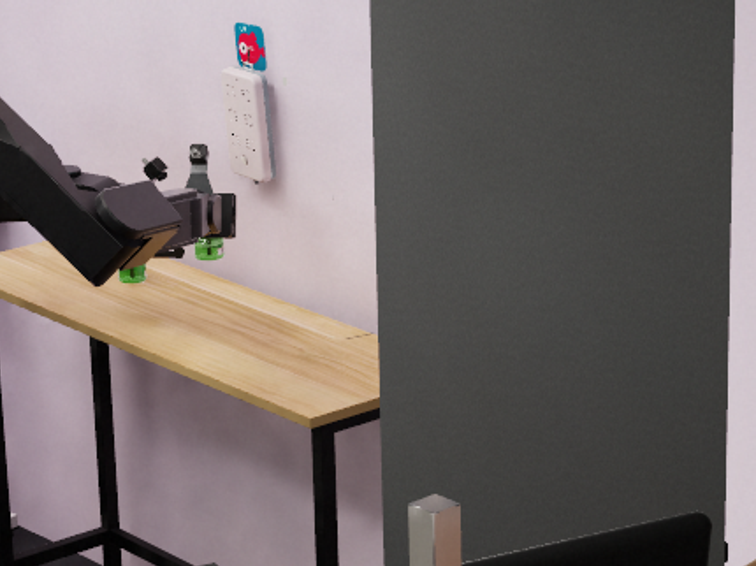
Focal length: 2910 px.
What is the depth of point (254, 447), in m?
4.89
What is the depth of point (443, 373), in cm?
381.3
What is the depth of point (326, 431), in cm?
419.7
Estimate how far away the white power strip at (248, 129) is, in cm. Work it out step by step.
Real size: about 19.3 cm
Edges: (242, 66), (255, 184)
Size in the image = sqrt((255 - 242)^2 + (184 - 66)^2) = 119 px
Distance from the camera = focal length * real size / size in the image = 2910 * 19.3 / 119 = 472.0 cm
